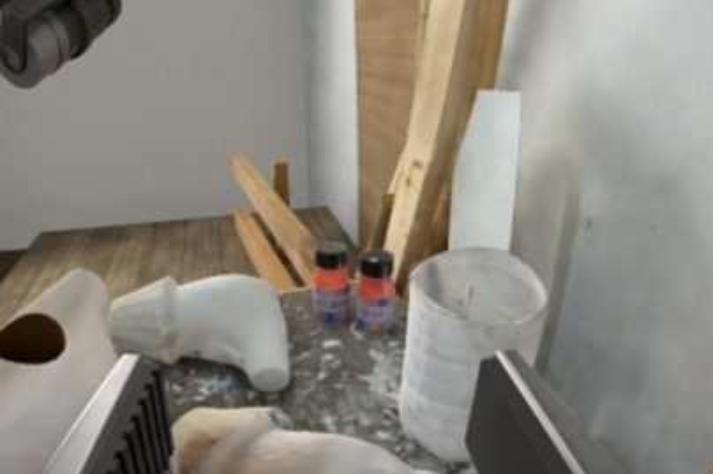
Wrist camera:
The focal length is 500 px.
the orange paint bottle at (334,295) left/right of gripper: right
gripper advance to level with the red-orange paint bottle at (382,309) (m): 0.383
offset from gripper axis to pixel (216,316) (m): 0.076 left; 0.150 down
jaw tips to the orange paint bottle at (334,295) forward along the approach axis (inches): 16.0
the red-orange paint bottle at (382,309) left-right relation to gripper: right
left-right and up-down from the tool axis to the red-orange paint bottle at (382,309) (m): 0.083 right; 0.173 down
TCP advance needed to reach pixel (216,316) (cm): 32.3
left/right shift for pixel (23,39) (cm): 25.1 left
